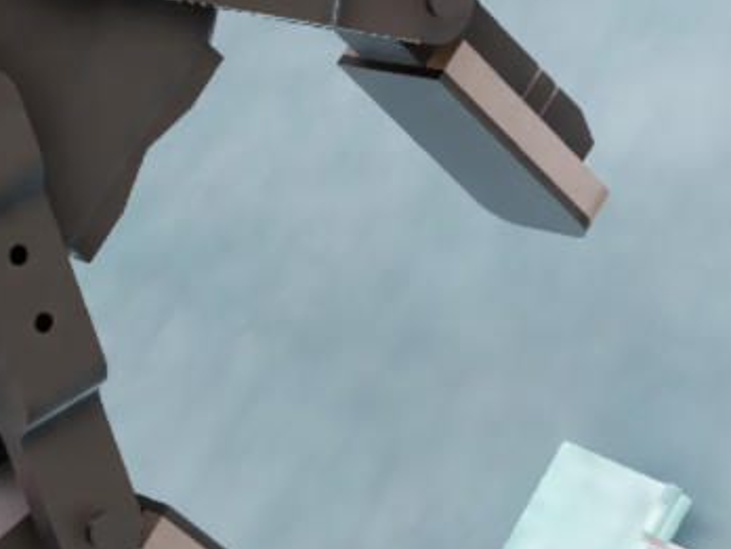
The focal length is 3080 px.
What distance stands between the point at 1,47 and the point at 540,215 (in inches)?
3.77

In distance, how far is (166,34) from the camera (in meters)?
0.37

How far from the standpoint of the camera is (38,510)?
0.37m

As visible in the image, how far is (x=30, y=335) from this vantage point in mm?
361

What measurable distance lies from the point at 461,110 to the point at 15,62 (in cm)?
7.0

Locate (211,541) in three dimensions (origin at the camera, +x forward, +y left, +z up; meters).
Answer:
(0.389, 0.020, -0.034)

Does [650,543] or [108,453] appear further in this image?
[650,543]

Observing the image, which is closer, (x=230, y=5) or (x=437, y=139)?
(x=230, y=5)

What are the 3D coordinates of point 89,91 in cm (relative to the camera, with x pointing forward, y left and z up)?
(36.8, 3.3, 2.2)

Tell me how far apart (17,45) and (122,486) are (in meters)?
0.06

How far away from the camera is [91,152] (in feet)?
1.21

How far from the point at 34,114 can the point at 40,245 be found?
16 millimetres

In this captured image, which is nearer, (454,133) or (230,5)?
(230,5)

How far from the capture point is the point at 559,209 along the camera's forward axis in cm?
41.9

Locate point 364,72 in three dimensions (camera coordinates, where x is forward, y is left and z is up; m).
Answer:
(0.414, 0.000, 0.027)

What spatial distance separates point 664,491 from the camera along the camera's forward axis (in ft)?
1.44

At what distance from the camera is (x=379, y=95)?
420 mm

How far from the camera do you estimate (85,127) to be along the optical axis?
369 mm

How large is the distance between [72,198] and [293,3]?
0.04 meters

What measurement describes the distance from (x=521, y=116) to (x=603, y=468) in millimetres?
61

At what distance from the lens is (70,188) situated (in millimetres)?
369
